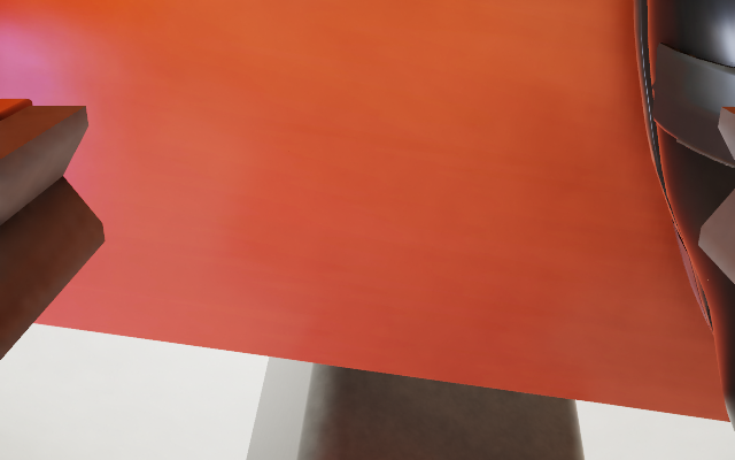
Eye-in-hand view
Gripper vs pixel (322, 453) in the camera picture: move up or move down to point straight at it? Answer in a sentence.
The gripper should go down.

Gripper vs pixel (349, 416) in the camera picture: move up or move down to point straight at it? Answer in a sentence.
The gripper should go down.

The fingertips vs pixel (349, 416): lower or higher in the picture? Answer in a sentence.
In the picture, the fingertips appear higher than pixel (349, 416).

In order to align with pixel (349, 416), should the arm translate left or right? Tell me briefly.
Going by the photo, left.

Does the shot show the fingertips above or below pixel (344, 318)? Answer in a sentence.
In the shot, the fingertips are above pixel (344, 318).

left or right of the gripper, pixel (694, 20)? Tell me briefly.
right

